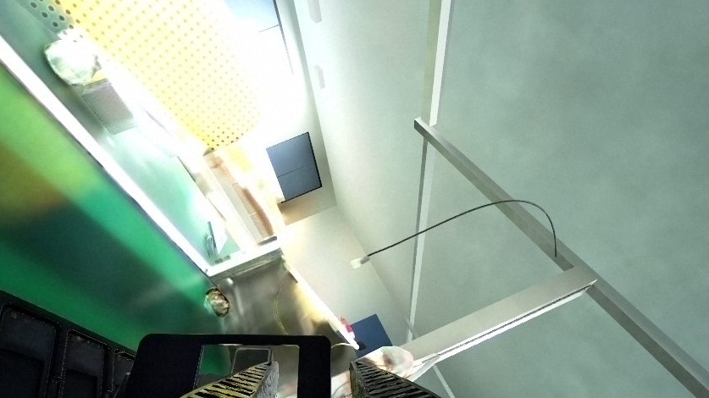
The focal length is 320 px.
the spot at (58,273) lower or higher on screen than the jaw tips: Higher
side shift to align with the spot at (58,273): Left 12.8in
